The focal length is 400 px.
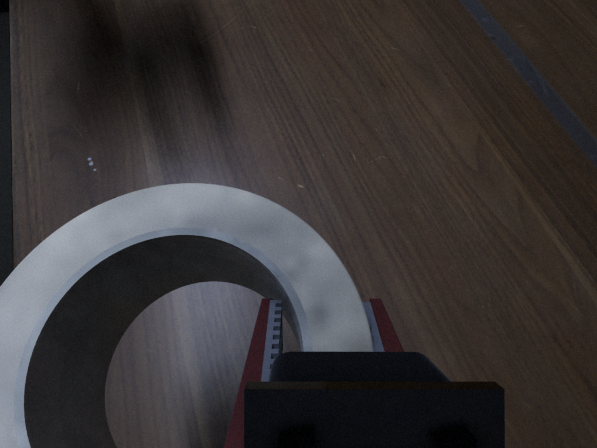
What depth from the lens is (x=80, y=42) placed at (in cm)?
39.9

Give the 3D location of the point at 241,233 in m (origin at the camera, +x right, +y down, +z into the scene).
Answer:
(-0.019, 0.003, 0.128)

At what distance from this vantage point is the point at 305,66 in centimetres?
38.1

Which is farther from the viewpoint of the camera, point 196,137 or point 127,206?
point 196,137

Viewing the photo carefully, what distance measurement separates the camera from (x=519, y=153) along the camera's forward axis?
0.334 metres

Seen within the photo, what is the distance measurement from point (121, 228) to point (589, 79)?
42.9 cm

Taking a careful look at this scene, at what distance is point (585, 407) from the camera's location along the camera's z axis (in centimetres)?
24.9

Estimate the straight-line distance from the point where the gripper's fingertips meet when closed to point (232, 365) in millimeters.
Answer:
146

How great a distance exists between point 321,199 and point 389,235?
0.197 feet

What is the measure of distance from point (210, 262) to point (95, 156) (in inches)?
9.66

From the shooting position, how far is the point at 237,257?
136mm

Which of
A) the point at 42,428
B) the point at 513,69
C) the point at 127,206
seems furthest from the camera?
the point at 513,69

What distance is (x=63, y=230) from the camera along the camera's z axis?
0.422ft

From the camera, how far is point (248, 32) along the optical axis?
15.84 inches

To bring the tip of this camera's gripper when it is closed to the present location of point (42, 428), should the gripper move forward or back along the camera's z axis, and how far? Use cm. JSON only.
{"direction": "back", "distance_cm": 2.9}

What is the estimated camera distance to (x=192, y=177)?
327 millimetres

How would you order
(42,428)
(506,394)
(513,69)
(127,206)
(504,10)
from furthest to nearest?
(504,10) > (513,69) > (506,394) > (127,206) > (42,428)

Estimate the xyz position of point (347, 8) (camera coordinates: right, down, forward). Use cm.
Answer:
(5.1, -22.7, 41.7)

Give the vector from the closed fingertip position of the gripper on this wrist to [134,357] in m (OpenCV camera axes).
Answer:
(-0.117, 0.055, 0.126)

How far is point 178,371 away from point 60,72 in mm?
311

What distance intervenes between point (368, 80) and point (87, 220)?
0.307 meters

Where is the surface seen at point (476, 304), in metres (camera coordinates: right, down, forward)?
(0.124, 0.057, 0.278)

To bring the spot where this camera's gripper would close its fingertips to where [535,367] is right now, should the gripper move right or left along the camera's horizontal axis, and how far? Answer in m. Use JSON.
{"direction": "right", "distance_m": 0.147}

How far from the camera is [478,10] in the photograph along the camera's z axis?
413mm

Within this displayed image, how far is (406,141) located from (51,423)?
12.10 inches

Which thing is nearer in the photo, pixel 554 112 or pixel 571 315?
pixel 571 315
